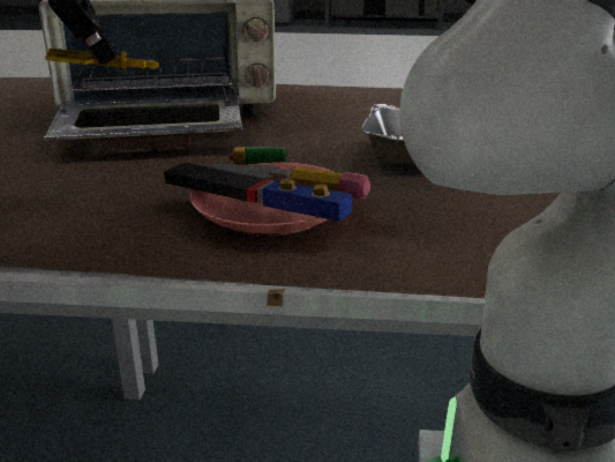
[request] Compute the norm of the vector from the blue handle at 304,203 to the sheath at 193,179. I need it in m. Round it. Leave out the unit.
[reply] 0.16
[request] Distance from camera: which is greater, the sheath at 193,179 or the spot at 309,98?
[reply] spot at 309,98
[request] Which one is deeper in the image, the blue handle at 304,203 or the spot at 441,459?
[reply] blue handle at 304,203
